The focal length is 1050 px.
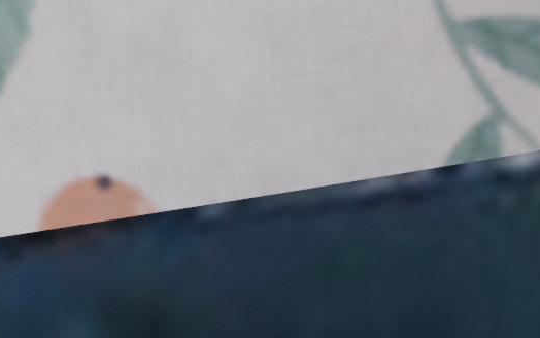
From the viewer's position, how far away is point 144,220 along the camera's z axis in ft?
0.655

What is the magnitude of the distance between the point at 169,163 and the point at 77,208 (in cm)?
1.9

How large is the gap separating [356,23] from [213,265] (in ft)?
0.175

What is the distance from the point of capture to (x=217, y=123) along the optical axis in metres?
0.200

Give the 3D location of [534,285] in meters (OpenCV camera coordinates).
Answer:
(0.050, 0.022, 0.199)

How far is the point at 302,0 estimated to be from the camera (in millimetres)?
201

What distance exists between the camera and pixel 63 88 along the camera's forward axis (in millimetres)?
200

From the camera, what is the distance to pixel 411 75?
20.0cm

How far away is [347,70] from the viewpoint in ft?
0.658

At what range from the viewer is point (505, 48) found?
0.201 metres

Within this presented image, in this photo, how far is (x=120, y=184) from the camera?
0.654ft

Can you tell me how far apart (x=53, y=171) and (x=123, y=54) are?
0.026 metres

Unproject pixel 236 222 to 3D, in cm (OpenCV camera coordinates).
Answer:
(-0.6, 1.0, 20.0)

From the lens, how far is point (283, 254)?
199 mm

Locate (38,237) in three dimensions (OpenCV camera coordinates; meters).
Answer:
(-0.044, 0.013, 0.200)
